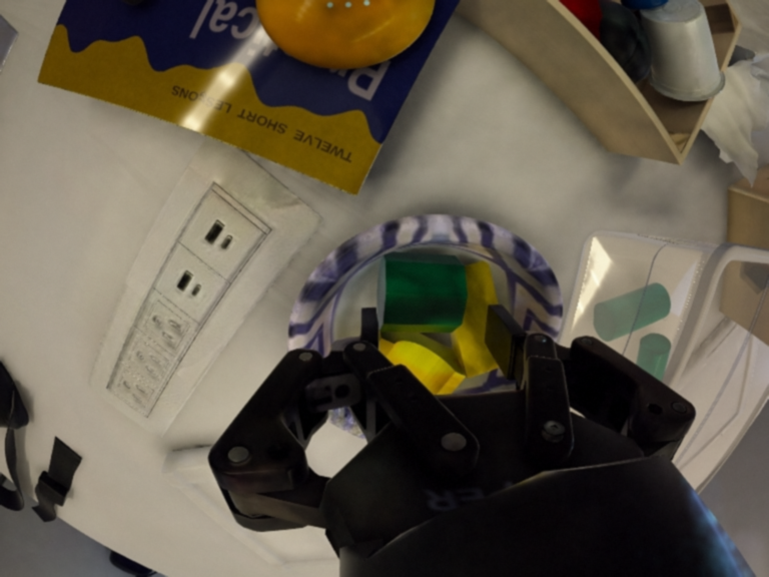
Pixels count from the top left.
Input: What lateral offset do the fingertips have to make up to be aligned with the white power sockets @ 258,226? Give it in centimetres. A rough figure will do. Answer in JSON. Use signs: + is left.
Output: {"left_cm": 9}
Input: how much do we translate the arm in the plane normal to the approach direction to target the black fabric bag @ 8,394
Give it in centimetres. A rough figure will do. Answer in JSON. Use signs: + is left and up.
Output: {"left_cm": 40, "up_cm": -9}
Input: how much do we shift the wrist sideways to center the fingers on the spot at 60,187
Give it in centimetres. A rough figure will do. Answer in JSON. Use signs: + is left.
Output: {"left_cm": 23}
